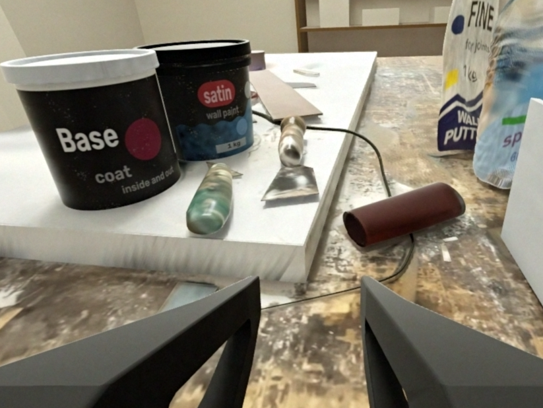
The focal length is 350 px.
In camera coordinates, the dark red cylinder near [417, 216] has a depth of 28.7 cm.
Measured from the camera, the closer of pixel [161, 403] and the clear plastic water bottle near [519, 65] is pixel [161, 403].
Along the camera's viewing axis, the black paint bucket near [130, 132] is 31.6 cm out.
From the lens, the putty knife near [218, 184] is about 30.8 cm away.
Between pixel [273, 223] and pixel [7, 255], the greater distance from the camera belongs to pixel [7, 255].
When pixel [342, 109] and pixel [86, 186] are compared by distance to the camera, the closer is pixel [86, 186].
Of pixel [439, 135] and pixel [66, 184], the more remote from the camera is pixel [439, 135].
